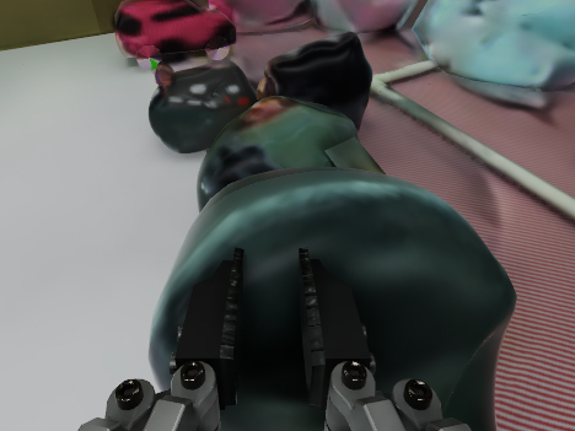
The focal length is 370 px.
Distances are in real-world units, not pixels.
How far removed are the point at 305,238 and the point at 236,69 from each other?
1.515ft

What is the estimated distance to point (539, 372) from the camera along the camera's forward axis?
35.1cm

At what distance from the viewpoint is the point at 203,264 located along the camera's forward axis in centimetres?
12.9

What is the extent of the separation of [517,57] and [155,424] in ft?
2.788

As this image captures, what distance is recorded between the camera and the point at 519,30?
685 millimetres

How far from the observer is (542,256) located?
17.52 inches

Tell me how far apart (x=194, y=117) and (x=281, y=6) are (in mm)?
522

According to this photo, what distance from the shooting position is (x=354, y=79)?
0.488m

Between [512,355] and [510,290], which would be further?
[512,355]

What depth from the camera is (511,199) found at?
51.0 centimetres

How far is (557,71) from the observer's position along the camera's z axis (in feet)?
2.325

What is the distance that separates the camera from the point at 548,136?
0.619 metres

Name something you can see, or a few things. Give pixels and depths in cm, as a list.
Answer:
- light blue plastic bag [479, 5]: 69.1 cm
- red toy car [170, 21]: 71.0 cm

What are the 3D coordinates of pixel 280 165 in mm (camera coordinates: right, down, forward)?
(-7, -51, 373)

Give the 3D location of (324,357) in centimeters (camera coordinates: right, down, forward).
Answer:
(0.9, 3.4, 9.2)

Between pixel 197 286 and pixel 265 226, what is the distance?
3.4cm

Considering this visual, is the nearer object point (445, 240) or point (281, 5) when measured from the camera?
point (445, 240)

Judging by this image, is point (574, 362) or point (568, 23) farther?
point (568, 23)
